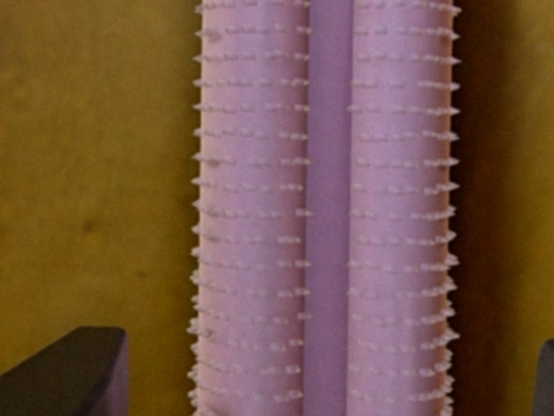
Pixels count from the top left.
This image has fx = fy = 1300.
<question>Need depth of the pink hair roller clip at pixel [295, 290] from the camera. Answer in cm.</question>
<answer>About 11.9 cm.</answer>
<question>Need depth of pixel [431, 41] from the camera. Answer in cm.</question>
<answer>About 11.7 cm.</answer>
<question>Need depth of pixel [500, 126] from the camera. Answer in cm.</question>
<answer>About 14.1 cm.</answer>
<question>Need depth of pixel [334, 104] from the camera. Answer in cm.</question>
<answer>About 11.9 cm.</answer>
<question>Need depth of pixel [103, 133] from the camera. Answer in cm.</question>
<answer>About 14.1 cm.</answer>
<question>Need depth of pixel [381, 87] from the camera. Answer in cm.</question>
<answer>About 11.7 cm.</answer>
